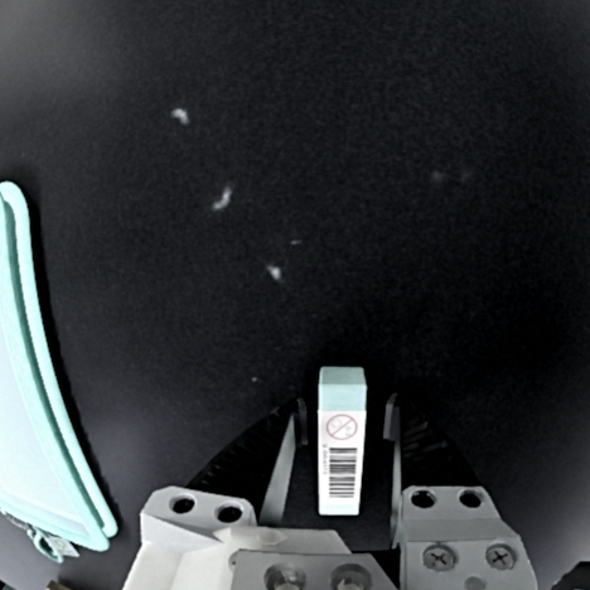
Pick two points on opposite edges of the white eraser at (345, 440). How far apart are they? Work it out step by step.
Physical span ≈ 1.5 cm
Opposite edges: (318, 440), (363, 440)
Apparent span = 363 - 318 = 45 px
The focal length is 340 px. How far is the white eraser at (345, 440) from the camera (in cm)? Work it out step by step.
Depth = focal length · physical span / apparent span = 340 · 1.5 / 45 = 11.3 cm
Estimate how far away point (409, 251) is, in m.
0.105
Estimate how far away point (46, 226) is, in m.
0.098
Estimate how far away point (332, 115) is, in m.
0.091
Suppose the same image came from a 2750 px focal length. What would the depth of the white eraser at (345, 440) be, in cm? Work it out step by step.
Depth = focal length · physical span / apparent span = 2750 · 1.5 / 45 = 91.7 cm
